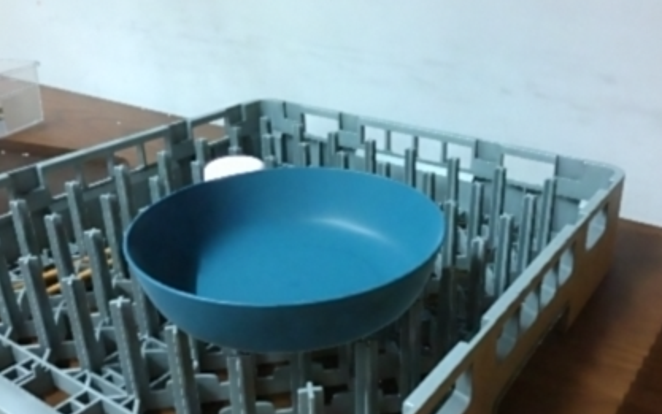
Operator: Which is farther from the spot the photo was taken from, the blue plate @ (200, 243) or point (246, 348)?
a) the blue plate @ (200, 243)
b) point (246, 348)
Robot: a)
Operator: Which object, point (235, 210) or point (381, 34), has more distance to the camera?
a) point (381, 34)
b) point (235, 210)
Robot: a)
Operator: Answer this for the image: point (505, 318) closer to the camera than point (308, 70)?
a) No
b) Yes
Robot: b)
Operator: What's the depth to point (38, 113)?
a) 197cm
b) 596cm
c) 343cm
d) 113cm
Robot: d)
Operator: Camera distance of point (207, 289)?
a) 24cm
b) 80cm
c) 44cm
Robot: c)
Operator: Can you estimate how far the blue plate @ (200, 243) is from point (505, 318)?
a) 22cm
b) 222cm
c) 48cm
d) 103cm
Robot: a)
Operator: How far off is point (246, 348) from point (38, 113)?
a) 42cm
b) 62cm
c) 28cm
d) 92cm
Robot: d)
